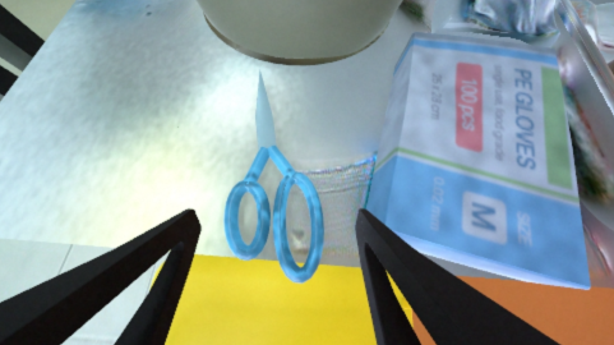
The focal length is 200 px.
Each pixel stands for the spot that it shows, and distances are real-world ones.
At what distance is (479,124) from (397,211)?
0.277ft

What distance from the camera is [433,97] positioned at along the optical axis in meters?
0.14

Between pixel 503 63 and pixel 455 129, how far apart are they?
0.244 feet

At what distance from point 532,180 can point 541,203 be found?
14 mm

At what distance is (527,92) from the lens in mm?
143

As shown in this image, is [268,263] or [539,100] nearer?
[539,100]

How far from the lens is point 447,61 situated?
0.16m

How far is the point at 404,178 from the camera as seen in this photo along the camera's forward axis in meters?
0.12

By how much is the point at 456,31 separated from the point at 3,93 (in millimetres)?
693

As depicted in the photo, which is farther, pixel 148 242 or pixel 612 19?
pixel 612 19

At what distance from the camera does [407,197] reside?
11.4 cm

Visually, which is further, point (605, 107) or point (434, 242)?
point (605, 107)

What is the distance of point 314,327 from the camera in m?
0.27

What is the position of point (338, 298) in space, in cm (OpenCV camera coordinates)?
(4.7, 18.7, 29.6)

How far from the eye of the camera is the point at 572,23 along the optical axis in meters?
0.15

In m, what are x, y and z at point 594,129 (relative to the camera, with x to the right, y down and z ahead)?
(0.195, -0.029, 0.143)

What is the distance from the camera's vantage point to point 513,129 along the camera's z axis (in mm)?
134
